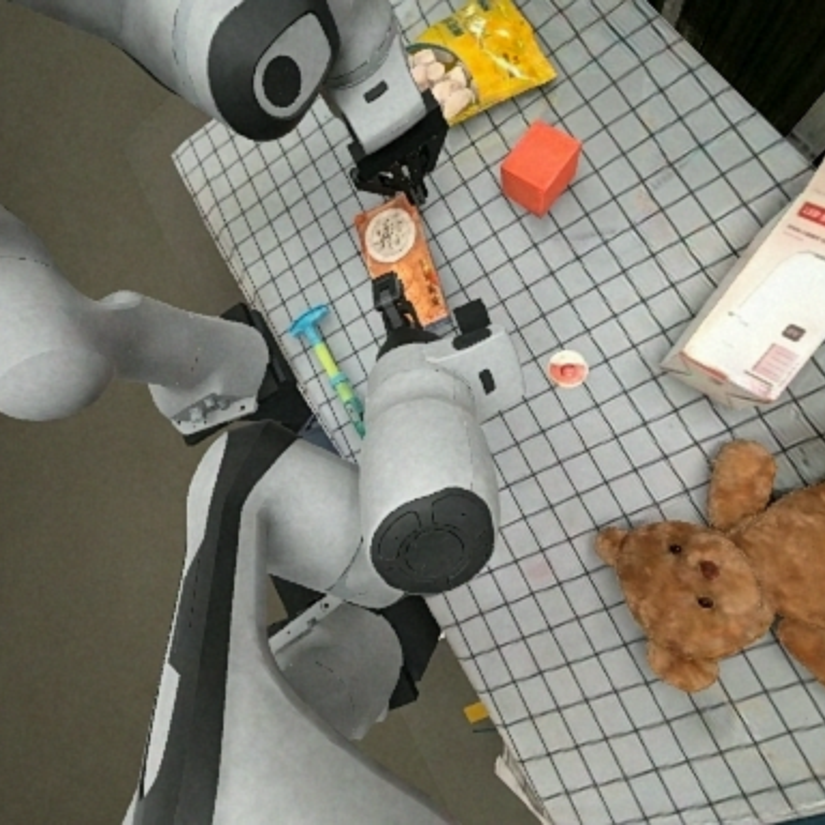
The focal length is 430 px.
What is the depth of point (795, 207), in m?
0.45
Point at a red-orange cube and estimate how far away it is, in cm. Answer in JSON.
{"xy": [533, 168], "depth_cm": 54.5}
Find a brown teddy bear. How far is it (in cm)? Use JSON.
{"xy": [761, 559], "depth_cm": 45.1}
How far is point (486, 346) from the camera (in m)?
0.33
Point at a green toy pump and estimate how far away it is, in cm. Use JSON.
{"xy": [312, 314], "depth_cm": 67.6}
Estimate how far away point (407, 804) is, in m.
0.15
